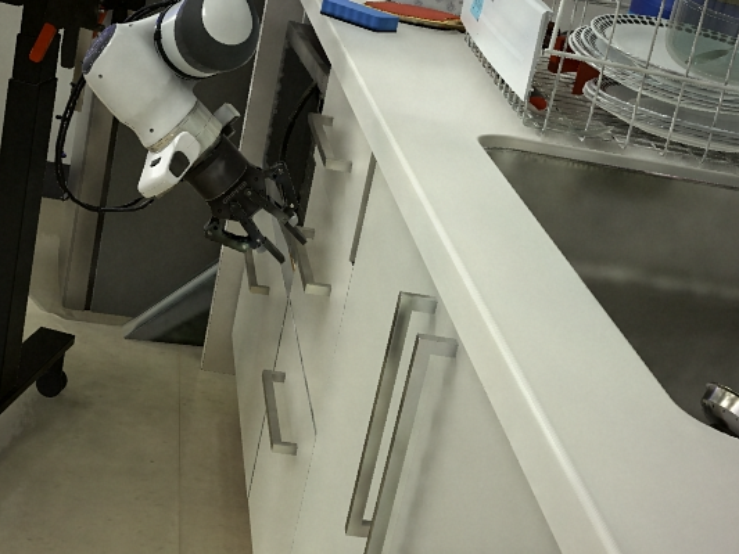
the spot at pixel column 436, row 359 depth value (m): 1.2
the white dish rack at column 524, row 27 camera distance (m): 1.5
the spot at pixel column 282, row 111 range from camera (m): 2.5
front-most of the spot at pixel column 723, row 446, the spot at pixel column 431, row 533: spot at pixel column 723, row 446
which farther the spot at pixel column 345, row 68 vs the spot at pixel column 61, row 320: spot at pixel column 61, row 320
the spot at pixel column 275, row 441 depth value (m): 1.8
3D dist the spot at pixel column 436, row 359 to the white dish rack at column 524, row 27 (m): 0.5
